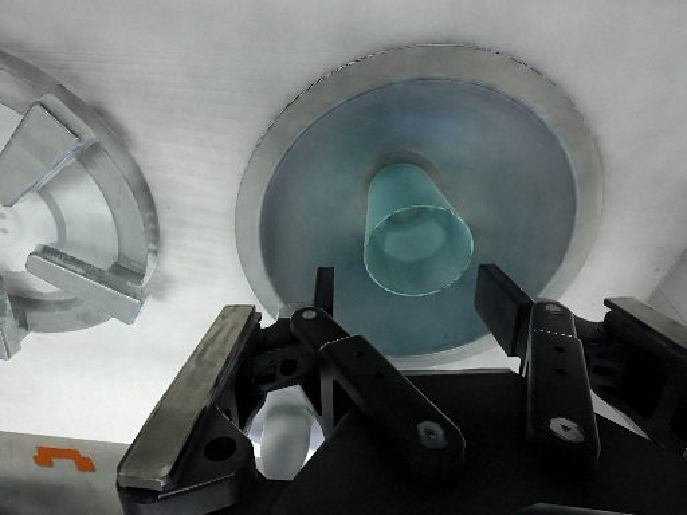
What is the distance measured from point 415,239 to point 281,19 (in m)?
0.130

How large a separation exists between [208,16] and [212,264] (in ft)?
0.341

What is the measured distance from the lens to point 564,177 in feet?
0.558

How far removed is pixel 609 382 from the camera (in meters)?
0.120

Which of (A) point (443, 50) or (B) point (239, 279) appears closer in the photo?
(A) point (443, 50)

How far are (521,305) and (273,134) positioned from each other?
110mm

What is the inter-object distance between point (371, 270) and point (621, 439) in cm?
11.8

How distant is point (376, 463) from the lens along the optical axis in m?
0.075

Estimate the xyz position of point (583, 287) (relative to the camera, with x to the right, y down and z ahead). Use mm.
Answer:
(121, 15, 198)

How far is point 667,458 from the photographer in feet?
0.248

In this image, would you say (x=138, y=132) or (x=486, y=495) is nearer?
(x=486, y=495)

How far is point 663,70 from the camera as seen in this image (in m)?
0.144

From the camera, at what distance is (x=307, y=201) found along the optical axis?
0.715 feet

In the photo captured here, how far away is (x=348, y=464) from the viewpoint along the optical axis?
75mm

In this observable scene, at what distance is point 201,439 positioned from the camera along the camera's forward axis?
0.251ft

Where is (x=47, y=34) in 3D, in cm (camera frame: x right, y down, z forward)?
(-10.4, -7.8, 13.8)

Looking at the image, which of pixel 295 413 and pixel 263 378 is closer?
pixel 263 378
